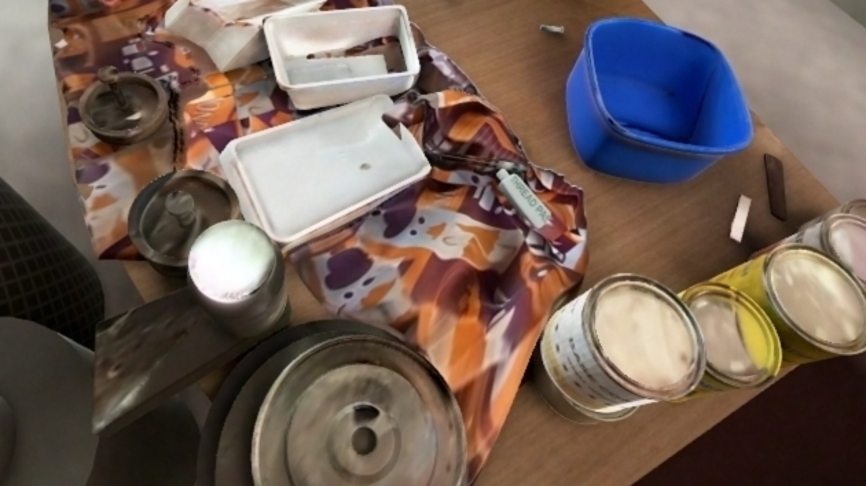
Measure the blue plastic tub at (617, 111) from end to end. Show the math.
True size ≈ 22.0 cm
Edge pixels: (659, 23), (659, 183)
Size in the image = 183 - 23 = 160 px
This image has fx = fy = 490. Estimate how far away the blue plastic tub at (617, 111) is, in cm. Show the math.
Depth = focal length * true size / size in the image = 490 * 22.0 / 160 = 67.4 cm
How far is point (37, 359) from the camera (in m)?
0.579
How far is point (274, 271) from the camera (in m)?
0.397
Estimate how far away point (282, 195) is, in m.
0.574
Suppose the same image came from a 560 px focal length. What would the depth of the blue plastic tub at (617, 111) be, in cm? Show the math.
Depth = focal length * true size / size in the image = 560 * 22.0 / 160 = 77.0 cm
